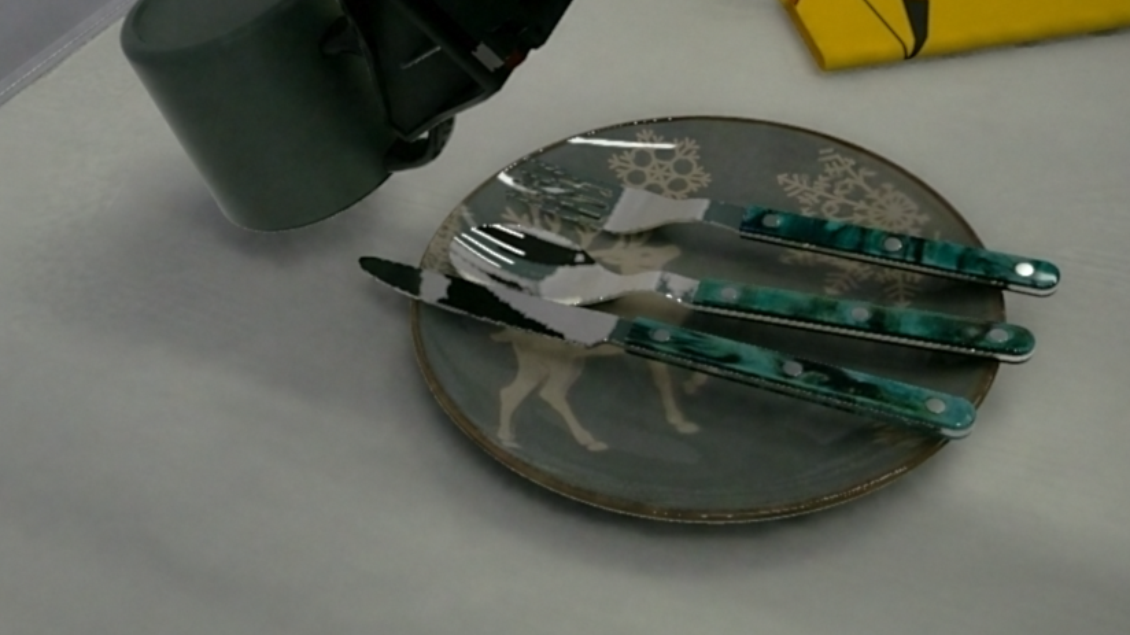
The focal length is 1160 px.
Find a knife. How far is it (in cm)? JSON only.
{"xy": [486, 305], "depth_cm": 43.1}
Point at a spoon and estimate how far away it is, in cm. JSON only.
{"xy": [509, 248], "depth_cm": 46.8}
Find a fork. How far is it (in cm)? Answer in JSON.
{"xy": [968, 266], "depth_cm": 41.9}
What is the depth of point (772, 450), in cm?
39.0
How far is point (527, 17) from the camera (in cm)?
35.0
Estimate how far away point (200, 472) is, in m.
0.414
